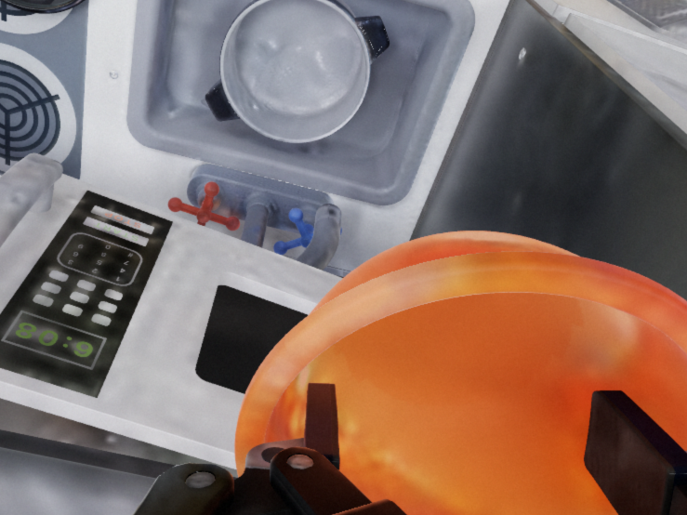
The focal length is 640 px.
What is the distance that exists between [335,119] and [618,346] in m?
0.438

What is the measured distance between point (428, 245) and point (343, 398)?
68 millimetres

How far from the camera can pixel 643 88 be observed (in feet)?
1.024

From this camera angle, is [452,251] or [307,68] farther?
[307,68]

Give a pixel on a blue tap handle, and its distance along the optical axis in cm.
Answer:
[307,237], 53.2 cm

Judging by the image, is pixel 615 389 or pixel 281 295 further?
pixel 281 295

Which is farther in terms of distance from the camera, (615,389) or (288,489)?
(615,389)

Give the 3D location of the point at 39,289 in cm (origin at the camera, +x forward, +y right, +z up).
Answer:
(26.5, -13.1, -1.4)

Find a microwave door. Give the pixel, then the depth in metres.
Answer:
(65, 262), 0.284 metres

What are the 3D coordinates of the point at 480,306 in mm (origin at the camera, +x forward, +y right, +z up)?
(178, 38, -14)

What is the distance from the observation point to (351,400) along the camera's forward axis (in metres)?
0.189

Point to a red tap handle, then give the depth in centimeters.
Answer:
[212,191], 50.8 centimeters

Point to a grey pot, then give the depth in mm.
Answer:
(287, 63), 585 mm

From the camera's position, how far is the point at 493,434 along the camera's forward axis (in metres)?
0.192

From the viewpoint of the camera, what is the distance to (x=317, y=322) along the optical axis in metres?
0.120

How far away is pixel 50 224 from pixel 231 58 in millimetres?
306

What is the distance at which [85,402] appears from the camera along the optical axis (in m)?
0.231

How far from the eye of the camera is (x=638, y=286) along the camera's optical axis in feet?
0.382

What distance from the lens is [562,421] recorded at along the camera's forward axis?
0.183 m

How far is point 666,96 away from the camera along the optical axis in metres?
0.294

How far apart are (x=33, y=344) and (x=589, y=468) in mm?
201
